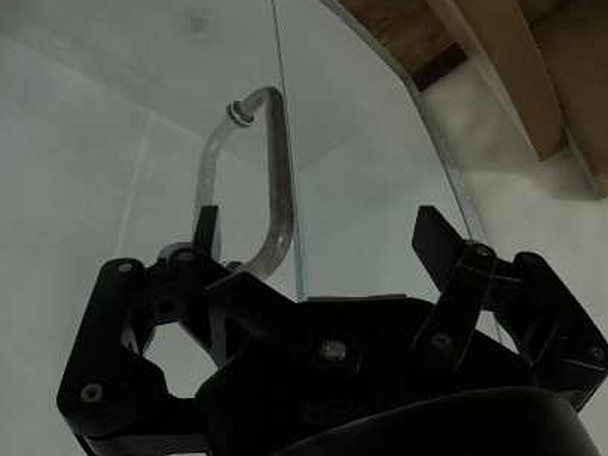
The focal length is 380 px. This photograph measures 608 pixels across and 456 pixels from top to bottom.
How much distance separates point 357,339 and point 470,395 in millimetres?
45

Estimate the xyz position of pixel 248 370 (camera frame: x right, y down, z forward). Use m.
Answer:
(-0.011, 0.031, 0.077)

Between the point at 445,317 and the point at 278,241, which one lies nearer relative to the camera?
the point at 445,317

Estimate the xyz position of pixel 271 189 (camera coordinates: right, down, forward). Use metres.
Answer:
(-0.025, -0.029, 0.283)

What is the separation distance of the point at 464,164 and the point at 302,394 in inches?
47.85

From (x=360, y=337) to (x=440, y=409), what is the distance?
0.154ft

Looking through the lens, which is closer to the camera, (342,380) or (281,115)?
(342,380)

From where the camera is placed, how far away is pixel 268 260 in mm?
260

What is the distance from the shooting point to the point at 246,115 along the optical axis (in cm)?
39.0

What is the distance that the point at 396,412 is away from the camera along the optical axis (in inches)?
1.72

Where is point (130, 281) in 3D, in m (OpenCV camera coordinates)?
(-0.048, 0.015, 0.095)

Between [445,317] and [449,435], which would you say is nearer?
[449,435]

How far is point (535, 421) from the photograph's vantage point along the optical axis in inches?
1.51

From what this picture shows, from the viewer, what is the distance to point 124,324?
0.08 metres

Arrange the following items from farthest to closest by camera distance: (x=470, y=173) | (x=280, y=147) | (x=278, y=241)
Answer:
1. (x=470, y=173)
2. (x=280, y=147)
3. (x=278, y=241)

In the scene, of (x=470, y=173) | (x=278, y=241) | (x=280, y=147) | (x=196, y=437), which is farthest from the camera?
(x=470, y=173)

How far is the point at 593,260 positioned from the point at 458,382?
972mm

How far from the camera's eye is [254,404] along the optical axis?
69 mm

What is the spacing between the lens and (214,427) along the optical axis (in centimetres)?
6.4

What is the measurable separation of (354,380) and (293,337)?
0.65 inches

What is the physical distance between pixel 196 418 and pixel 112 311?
36mm

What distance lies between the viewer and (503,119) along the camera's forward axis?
1076mm

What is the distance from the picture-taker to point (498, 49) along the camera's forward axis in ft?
1.95
